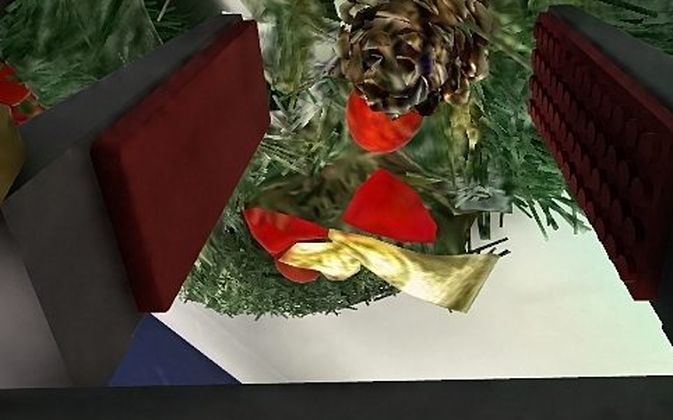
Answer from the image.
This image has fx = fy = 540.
(1) From the camera's point of view, is the brown pine cone near <404, 62> more than 150 millimetres away?
Solution: No
(2) How far off is pixel <205, 31> from whoever took this picture, in mm? Tell me briefly.
Solution: About 90 millimetres.
(3) For this image, is the camera closer to pixel <141, 94> or not, when compared with pixel <640, 339>?
Solution: Yes
(4) What is the distance between the camera and pixel <14, 369>, in mm? Tell me briefly.
Solution: 52 millimetres from the camera.
(5) Let me know whether pixel <508, 338> is farther from the camera than 500 millimetres.
Solution: No
